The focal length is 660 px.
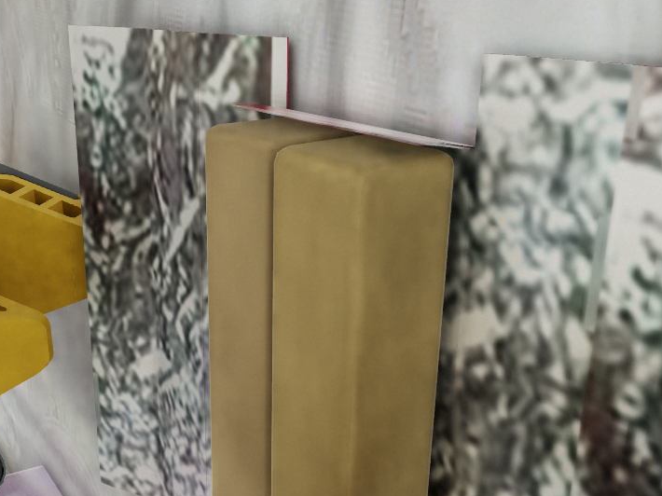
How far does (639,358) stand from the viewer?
10.5 cm

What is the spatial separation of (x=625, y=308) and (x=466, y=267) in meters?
0.03

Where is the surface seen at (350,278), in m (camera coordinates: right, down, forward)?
(0.003, 0.005, 0.111)

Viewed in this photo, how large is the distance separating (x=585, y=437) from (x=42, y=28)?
0.808 ft

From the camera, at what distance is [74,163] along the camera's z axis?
0.26 m

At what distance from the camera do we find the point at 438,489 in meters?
0.14

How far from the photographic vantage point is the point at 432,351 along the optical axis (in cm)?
13.0

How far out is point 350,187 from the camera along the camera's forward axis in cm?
10.5

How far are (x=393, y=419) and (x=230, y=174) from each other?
0.06 metres

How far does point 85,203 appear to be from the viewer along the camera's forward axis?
204 mm

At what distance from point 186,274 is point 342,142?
0.08 metres

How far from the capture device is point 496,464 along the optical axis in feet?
0.43

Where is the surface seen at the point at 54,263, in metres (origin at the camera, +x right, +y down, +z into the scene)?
(-0.096, 0.005, 0.230)

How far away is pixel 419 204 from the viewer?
0.377ft

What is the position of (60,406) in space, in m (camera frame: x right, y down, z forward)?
(-0.134, 0.078, 0.335)

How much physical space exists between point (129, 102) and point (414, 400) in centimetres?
11.7

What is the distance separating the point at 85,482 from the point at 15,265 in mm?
143

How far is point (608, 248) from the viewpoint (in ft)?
0.34
